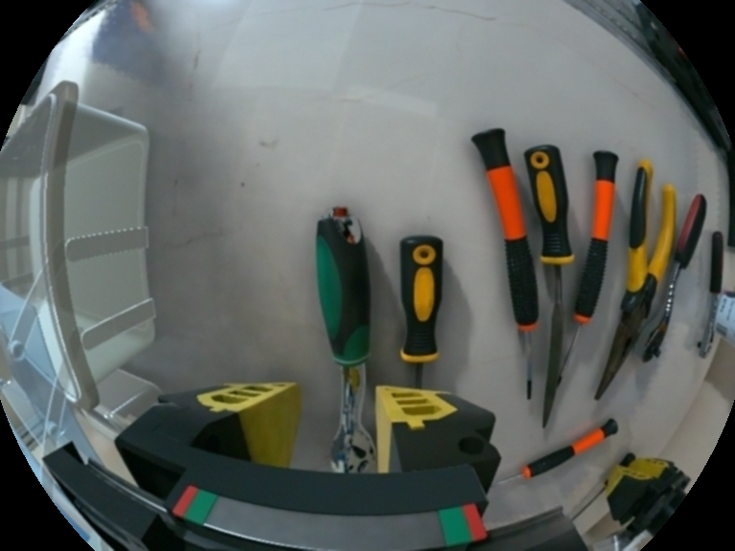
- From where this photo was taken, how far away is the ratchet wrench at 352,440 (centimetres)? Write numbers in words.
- twelve centimetres
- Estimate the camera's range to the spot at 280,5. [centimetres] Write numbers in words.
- nine centimetres
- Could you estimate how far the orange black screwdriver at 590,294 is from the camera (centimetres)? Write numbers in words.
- eleven centimetres
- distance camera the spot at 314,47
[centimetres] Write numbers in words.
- ten centimetres
